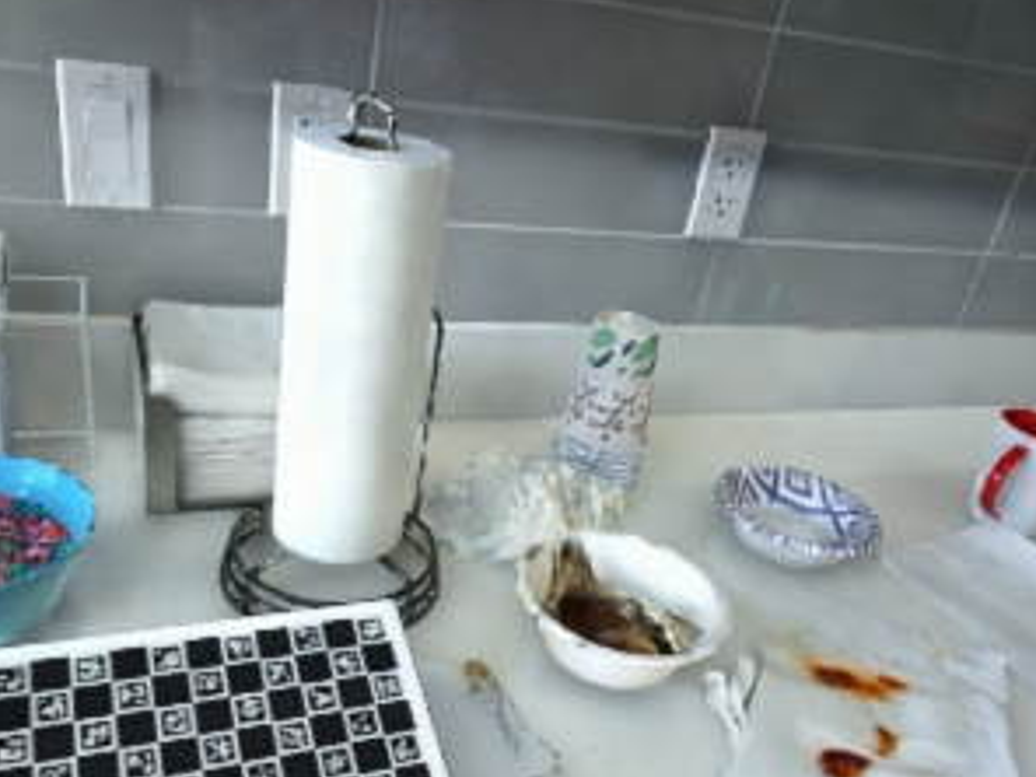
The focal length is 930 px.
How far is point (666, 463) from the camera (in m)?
0.98
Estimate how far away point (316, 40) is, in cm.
78.0
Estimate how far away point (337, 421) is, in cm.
61.0
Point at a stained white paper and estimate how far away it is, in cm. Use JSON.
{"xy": [890, 736], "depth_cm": 65.8}
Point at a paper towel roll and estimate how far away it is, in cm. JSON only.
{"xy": [362, 271], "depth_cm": 56.1}
